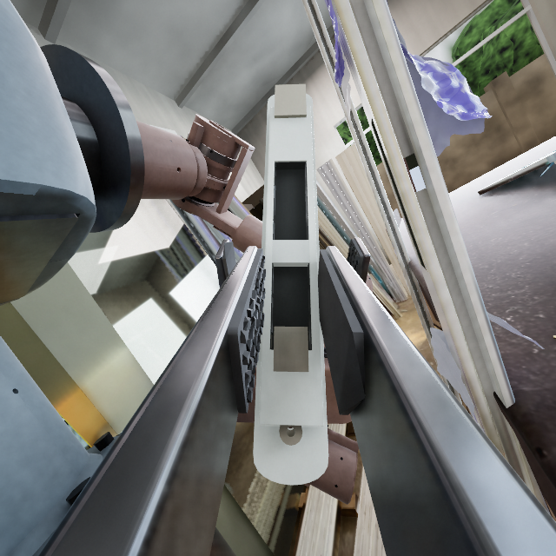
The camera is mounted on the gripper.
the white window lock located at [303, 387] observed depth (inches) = 3.0
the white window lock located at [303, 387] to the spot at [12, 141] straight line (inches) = 7.0
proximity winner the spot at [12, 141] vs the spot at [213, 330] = spot at [213, 330]
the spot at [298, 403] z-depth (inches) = 2.9
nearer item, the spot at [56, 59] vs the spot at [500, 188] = spot at [56, 59]
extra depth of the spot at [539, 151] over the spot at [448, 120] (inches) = 36.6
